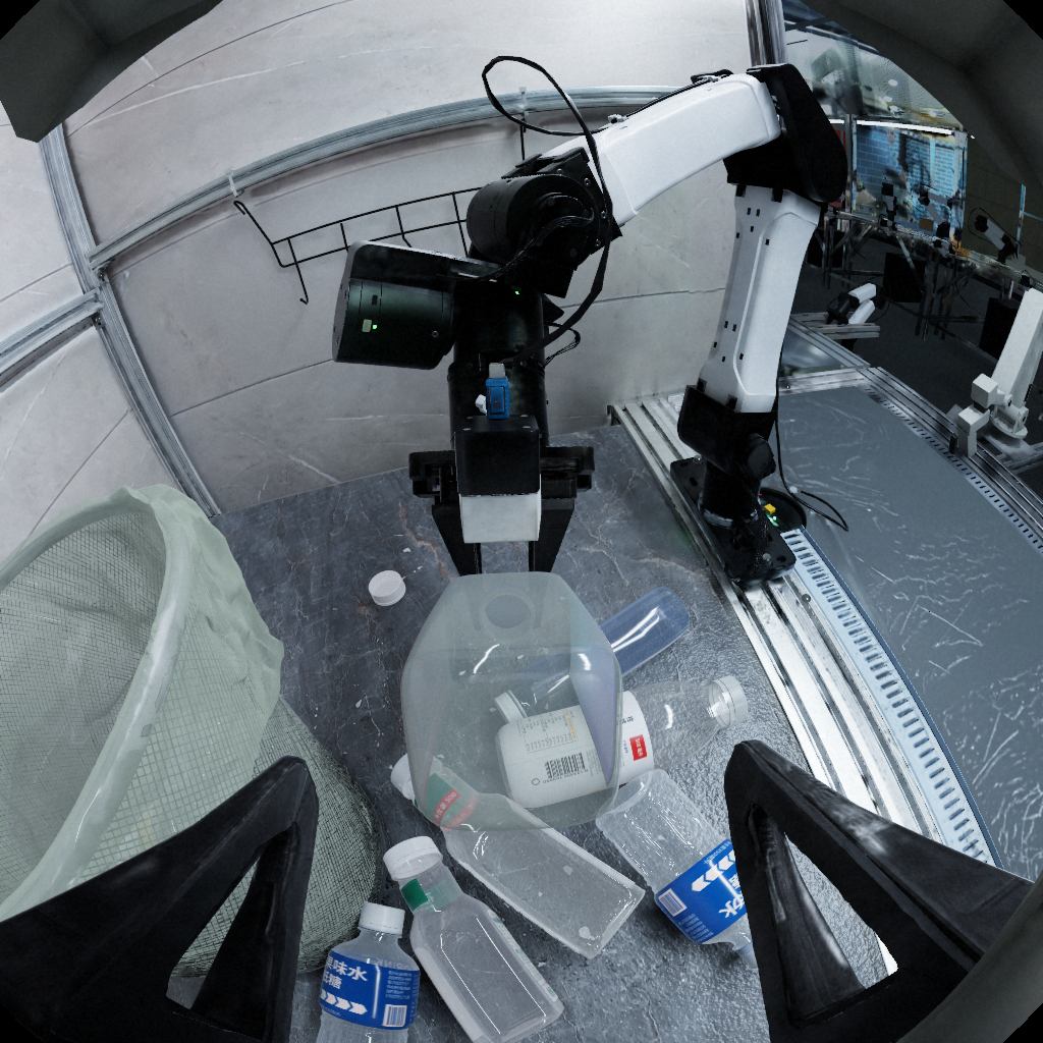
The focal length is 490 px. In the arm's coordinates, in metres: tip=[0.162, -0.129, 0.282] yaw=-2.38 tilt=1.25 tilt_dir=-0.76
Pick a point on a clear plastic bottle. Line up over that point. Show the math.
Clear plastic bottle: pixel (509, 757)
Going straight down, the gripper lands at: (577, 890)
Gap right in the picture ≈ -0.007 m
Gap up in the picture ≈ 0.019 m
Picture right, in the arm's axes = (cos(yaw), sin(yaw)) = (cos(-2.38), sin(-2.38)) = (-0.724, -0.690)
Picture up, in the arm's axes = (-sin(yaw), cos(yaw)) = (0.690, -0.724)
Move = gap right × picture right + gap up × picture up = -0.007 × (-0.724, -0.690) + 0.019 × (0.690, -0.724) = (0.018, -0.009) m
Target = tip + move = (0.162, -0.129) + (0.018, -0.009) = (0.180, -0.138) m
Distance to move = √(0.018² + (-0.009)²) = 0.02012 m
Lined up already (within 0.02 m)? 0.02012 ≥ 0.02, so no
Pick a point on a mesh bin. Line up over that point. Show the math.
Mesh bin: pixel (378, 849)
Going straight down, the gripper lands at: (577, 890)
Gap right in the picture ≈ -0.150 m
Gap up in the picture ≈ 0.038 m
Picture right, in the arm's axes = (cos(yaw), sin(yaw)) = (cos(-2.38), sin(-2.38)) = (-0.724, -0.690)
Picture up, in the arm's axes = (-sin(yaw), cos(yaw)) = (0.690, -0.724)
Move = gap right × picture right + gap up × picture up = -0.150 × (-0.724, -0.690) + 0.038 × (0.690, -0.724) = (0.135, 0.076) m
Target = tip + move = (0.162, -0.129) + (0.135, 0.076) = (0.297, -0.053) m
Distance to move = √(0.135² + 0.076²) = 0.155 m
Lined up already (within 0.02 m)? 0.155 ≥ 0.02, so no
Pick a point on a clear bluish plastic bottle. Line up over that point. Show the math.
Clear bluish plastic bottle: pixel (630, 639)
Going straight down, the gripper lands at: (577, 890)
Gap right in the picture ≈ 0.061 m
Gap up in the picture ≈ 0.195 m
Picture right, in the arm's axes = (cos(yaw), sin(yaw)) = (cos(-2.38), sin(-2.38)) = (-0.724, -0.690)
Picture up, in the arm's axes = (-sin(yaw), cos(yaw)) = (0.690, -0.724)
Move = gap right × picture right + gap up × picture up = 0.061 × (-0.724, -0.690) + 0.195 × (0.690, -0.724) = (0.090, -0.183) m
Target = tip + move = (0.162, -0.129) + (0.090, -0.183) = (0.252, -0.312) m
Distance to move = √(0.090² + (-0.183)²) = 0.204 m
Lined up already (within 0.02 m)? 0.204 ≥ 0.02, so no
